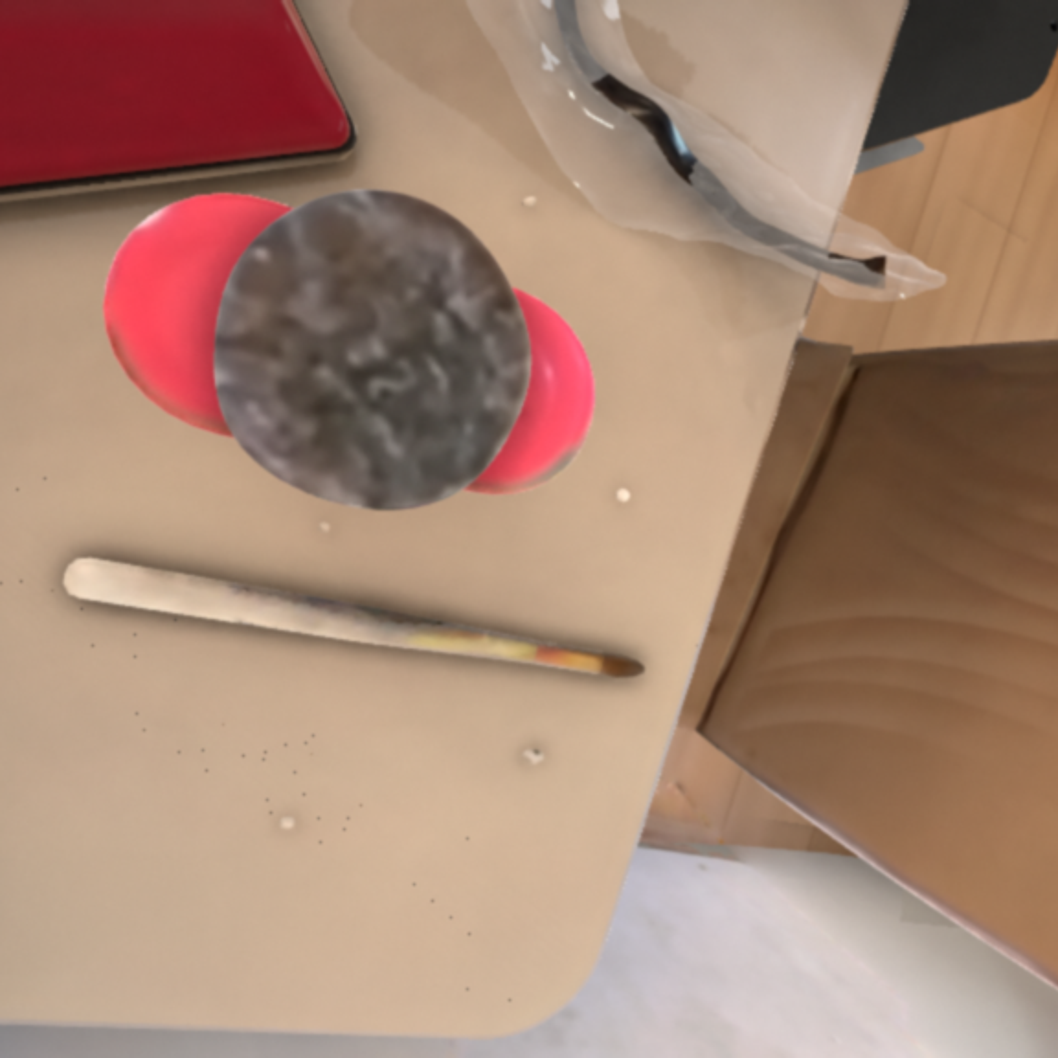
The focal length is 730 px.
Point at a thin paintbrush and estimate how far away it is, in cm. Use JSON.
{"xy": [243, 599], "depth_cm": 25.0}
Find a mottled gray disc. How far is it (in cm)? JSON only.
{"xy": [432, 373], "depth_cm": 15.6}
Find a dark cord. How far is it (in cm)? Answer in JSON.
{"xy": [605, 96], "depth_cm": 26.9}
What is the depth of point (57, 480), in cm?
23.6
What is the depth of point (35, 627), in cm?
23.8
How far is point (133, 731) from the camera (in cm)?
25.2
